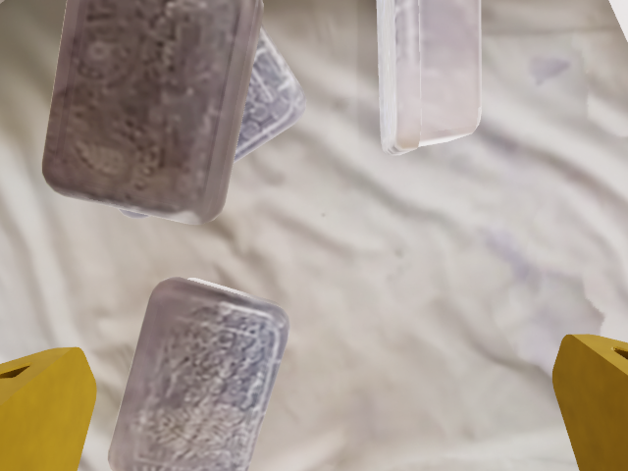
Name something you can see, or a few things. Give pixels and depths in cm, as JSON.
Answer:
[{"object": "packed box", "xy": [433, 92], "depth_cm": 24.1}]

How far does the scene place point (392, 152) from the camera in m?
0.285

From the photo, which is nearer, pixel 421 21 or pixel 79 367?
pixel 79 367

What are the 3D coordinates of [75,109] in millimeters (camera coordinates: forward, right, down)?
(230, -118, -62)

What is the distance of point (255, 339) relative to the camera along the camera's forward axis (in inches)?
11.36

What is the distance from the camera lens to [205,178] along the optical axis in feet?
0.761

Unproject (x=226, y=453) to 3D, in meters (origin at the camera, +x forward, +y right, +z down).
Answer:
(0.298, -0.057, 0.141)

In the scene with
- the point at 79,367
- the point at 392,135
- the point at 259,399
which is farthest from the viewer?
the point at 259,399

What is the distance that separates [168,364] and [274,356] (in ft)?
0.221

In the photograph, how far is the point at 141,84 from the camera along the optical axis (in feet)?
0.748

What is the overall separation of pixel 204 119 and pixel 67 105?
6.7cm

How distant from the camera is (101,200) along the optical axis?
0.233 meters

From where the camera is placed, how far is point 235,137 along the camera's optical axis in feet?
0.758

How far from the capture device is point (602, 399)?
0.079 meters

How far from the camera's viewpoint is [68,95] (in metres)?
0.228

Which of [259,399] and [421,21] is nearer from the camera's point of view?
[421,21]

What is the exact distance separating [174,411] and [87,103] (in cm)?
19.1
